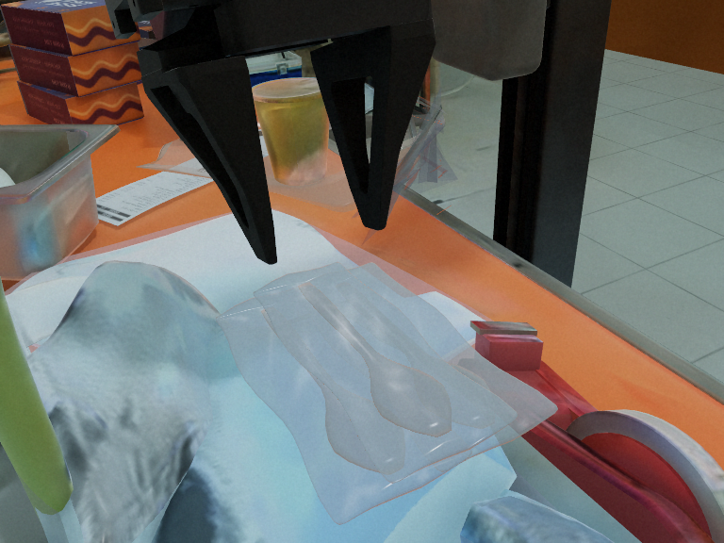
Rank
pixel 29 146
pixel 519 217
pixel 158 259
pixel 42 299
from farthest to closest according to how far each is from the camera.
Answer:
pixel 519 217 > pixel 29 146 > pixel 158 259 > pixel 42 299

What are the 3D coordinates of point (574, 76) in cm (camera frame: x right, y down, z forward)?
(31.0, -28.4, 93.1)

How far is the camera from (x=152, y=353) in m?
0.244

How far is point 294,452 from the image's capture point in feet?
0.764

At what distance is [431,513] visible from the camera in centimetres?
21.1

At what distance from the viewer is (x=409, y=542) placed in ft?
0.687

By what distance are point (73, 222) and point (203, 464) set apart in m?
0.417

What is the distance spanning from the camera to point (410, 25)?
0.703ft

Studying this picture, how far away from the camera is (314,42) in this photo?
9.82 inches

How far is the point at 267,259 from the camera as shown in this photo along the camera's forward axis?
0.771 feet

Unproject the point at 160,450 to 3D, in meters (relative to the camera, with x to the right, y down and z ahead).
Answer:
(-0.070, 0.062, 0.222)

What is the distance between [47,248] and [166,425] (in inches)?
14.90

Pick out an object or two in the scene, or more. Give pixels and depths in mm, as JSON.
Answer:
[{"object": "food box", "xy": [117, 62], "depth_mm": 889}, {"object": "tape roll", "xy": [662, 465], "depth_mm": 238}, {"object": "clear wrapped spoon", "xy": [383, 361], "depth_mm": 228}]

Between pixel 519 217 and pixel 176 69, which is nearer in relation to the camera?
pixel 176 69

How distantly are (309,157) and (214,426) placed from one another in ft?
1.566

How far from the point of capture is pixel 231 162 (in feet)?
0.676

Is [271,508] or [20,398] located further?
[271,508]

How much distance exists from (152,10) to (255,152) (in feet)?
0.168
